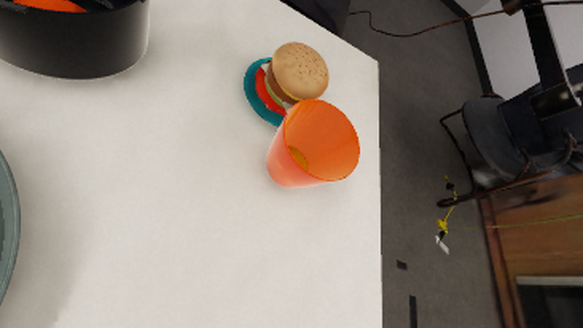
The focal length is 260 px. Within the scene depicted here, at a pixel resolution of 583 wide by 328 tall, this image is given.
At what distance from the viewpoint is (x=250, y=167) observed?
275 millimetres

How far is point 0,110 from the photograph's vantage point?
0.212 metres

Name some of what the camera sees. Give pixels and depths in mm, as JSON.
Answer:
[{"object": "orange cup", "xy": [322, 152], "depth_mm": 281}, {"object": "toy burger tomato", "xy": [262, 83], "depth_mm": 289}, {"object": "chair", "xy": [513, 148], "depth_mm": 1318}, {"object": "toy burger top bun", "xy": [306, 67], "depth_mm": 260}]

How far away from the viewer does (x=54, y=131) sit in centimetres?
22.1

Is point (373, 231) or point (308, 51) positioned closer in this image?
point (308, 51)

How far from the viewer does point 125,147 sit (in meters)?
0.236

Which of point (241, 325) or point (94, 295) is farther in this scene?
point (241, 325)

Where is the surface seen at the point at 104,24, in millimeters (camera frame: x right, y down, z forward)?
(-119, -93, 187)

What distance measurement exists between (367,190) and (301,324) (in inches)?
6.56

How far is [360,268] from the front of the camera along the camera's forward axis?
0.952 feet

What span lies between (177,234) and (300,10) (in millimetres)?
370

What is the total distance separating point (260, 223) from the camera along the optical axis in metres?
0.260

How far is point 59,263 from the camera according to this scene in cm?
19.9

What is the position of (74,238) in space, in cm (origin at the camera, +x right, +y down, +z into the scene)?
(-14.3, 5.0, 20.6)

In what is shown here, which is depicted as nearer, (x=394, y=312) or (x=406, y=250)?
(x=394, y=312)

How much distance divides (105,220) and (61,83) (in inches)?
4.55

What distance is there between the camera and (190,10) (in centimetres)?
30.6
